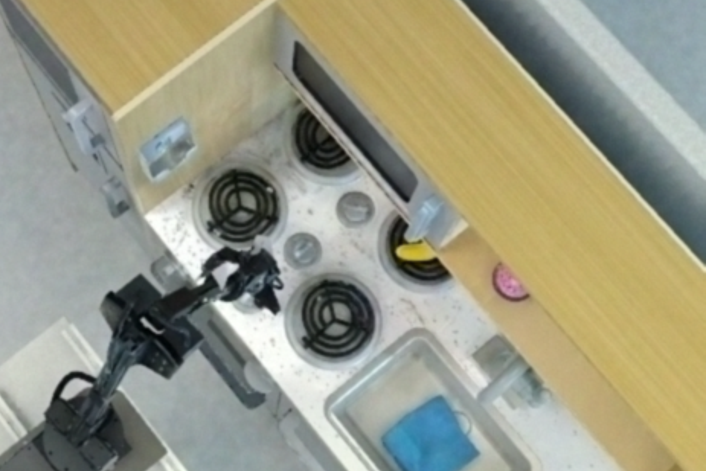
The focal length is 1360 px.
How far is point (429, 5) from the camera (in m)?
1.513
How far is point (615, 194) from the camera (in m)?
1.450
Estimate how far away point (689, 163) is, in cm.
149.4
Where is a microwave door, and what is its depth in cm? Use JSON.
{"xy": [388, 160], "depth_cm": 159.5}
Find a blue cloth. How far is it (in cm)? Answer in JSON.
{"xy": [418, 445], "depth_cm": 188.3}
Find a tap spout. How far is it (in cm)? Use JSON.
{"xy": [487, 398], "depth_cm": 167.3}
